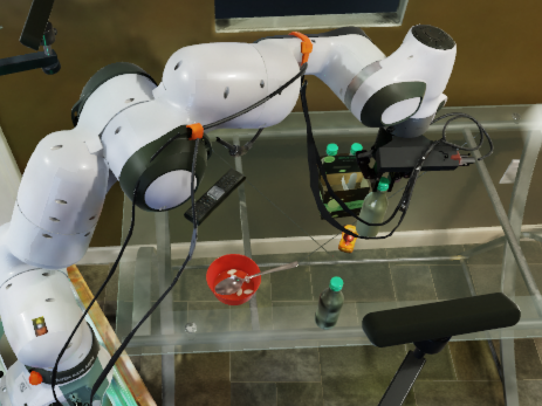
Input: Find the distance between the bottle at <324, 312> and the camera. (Unit: centimetres) Leave out the unit.
Output: 121.8
Input: Need the closer of the black remote control at <227, 187> and the spot at <412, 101> to the camera.
Output: spot at <412, 101>
Input: Find the distance between the red bowl at <235, 261> and the camera. (Unit: centimetres) Leave out the unit.
Output: 133.7
Input: the spot at <344, 76> vs the spot at <166, 140>, which is further away
Output: spot at <344, 76>
Input: Answer this for the image: the spot at <237, 267> closer to the camera than the spot at <34, 353>?
Output: Nope.
Input: From the camera, how far is the spot at <451, 328> in centimetres? Leave out the unit.
Output: 66.3
Input: Estimate how far from the lens the spot at <171, 73> is. (Unit: centimetres) Leave out the unit.
Output: 71.9
